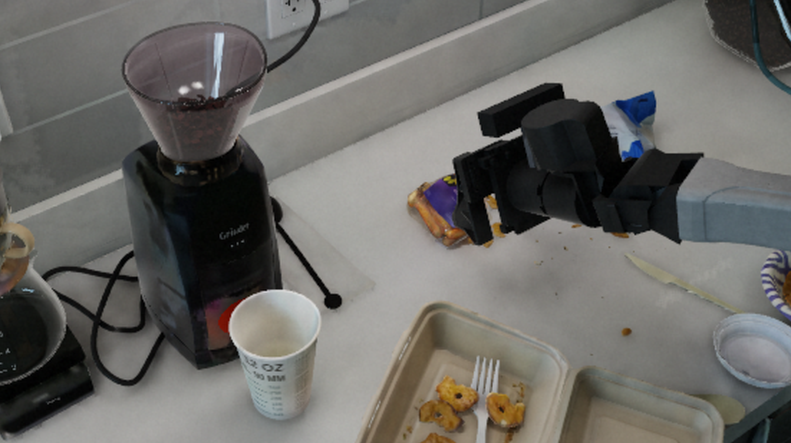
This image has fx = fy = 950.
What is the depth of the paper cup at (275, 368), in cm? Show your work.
True span ≈ 13.5 cm
Edge pixels: (275, 289), (275, 420)
Span in pixels = 420 - 289 = 131 px
Depth = focal length · true span / span in pixels = 950 · 13.5 / 131 = 97.9 cm
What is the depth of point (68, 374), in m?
1.010
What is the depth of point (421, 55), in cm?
128.6
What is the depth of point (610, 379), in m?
0.949
